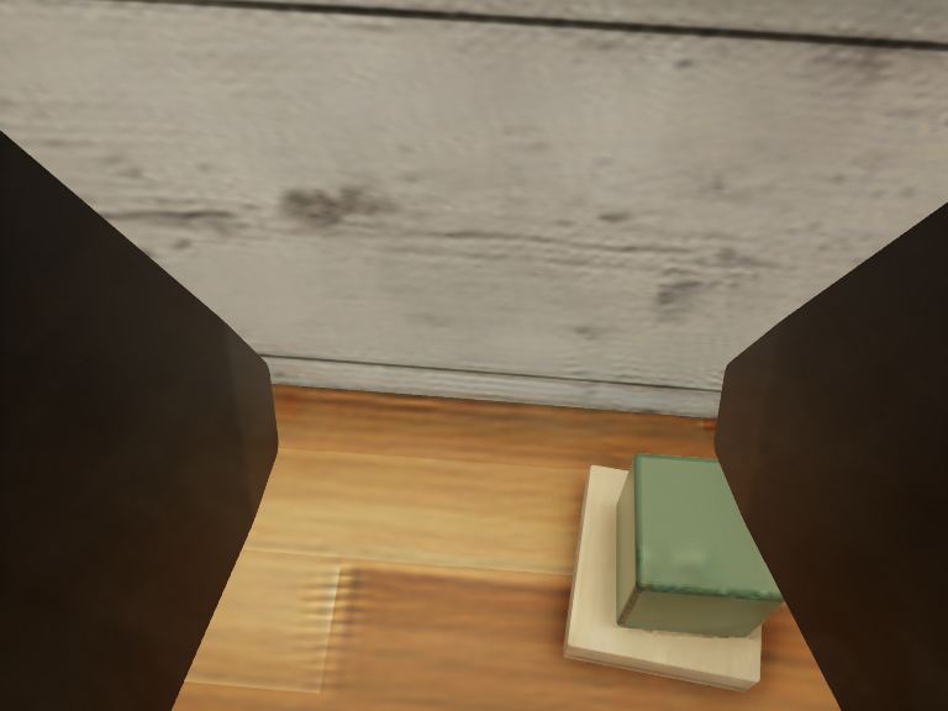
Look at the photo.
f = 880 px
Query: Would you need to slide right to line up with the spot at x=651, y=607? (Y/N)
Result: Y.
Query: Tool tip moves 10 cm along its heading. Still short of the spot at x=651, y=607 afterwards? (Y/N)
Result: N.
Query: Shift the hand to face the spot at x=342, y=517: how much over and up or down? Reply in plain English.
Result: Move 3.5 cm left and 8.6 cm down.
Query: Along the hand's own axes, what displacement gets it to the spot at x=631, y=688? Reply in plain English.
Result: Go 3.3 cm right, 10.7 cm down and 5.1 cm forward.
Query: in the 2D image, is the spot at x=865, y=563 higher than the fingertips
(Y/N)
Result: N.
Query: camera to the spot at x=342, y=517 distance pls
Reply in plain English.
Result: Approximately 21.9 cm.
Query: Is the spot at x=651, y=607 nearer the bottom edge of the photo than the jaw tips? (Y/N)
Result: Y.
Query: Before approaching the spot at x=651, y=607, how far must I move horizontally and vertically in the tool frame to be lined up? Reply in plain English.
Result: Aligning the claw with the spot at x=651, y=607 in gripper coordinates takes 3.3 cm right and 7.6 cm down.
